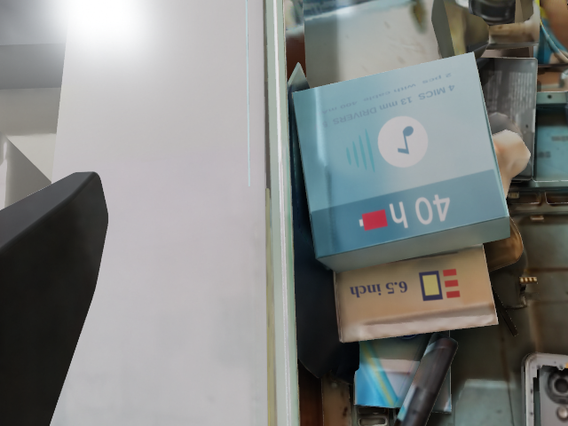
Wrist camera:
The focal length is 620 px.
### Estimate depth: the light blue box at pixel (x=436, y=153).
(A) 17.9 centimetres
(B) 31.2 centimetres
B

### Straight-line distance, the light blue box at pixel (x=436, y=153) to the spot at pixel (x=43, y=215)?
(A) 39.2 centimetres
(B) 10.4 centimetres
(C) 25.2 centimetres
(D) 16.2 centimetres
C

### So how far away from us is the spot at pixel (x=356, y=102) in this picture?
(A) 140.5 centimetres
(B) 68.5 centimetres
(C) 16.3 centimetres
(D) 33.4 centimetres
D

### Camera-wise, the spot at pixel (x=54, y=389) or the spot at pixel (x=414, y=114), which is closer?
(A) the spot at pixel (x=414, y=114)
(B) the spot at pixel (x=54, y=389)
B

